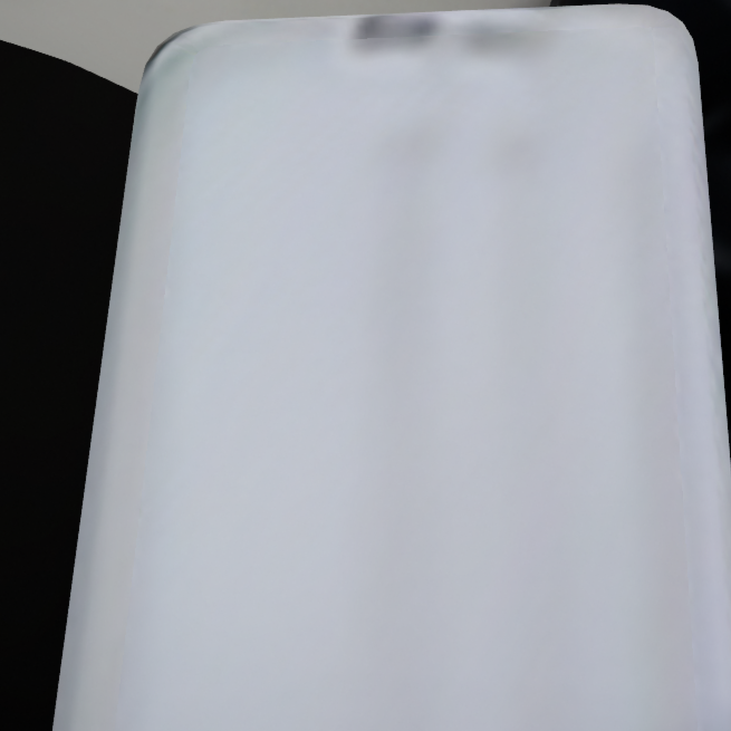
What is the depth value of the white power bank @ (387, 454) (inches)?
about 4.4 in
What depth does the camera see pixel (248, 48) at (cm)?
about 12.9 cm
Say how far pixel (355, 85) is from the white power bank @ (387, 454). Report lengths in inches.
about 1.8 in
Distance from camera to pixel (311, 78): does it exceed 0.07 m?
yep
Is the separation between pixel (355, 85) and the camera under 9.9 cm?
nope
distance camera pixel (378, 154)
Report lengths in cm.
about 12.4 cm
